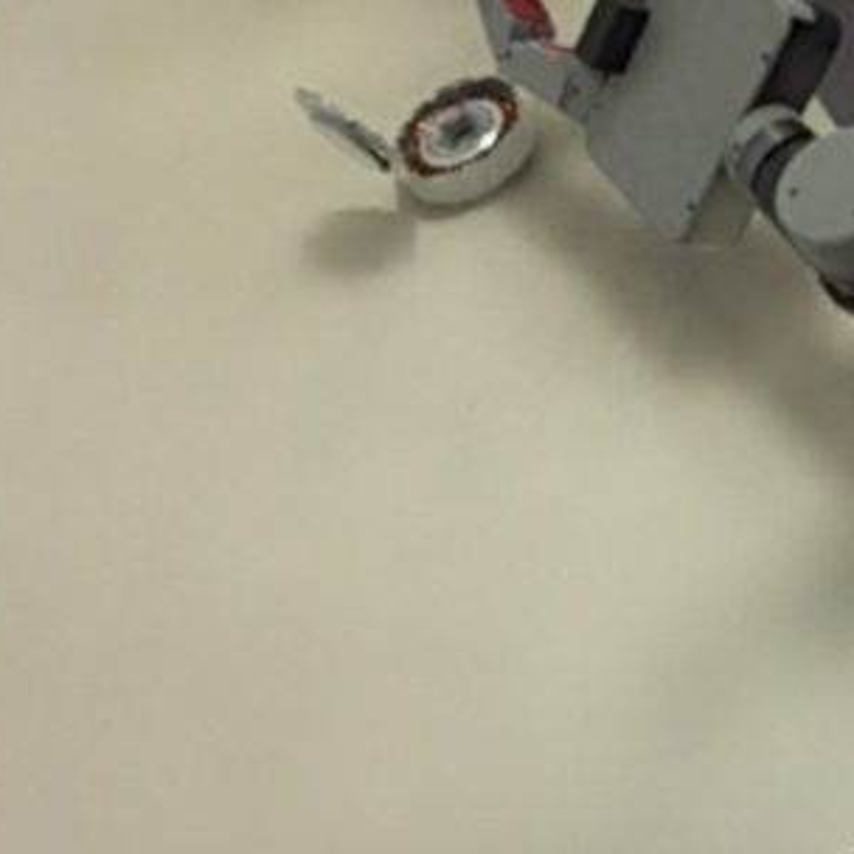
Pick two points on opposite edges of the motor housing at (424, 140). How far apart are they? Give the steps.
True size ≈ 12.9 cm
Opposite edges: (337, 147), (533, 133)
Size in the image = √((533 − 337)² + (147 − 133)²) = 196 px
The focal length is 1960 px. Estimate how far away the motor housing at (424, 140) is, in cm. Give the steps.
Depth = focal length × true size / size in the image = 1960 × 12.9 / 196 = 129.0 cm
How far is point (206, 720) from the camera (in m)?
1.099
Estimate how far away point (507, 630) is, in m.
1.044
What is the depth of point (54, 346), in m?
1.394
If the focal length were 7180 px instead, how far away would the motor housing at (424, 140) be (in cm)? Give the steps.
Depth = focal length × true size / size in the image = 7180 × 12.9 / 196 = 472.6 cm
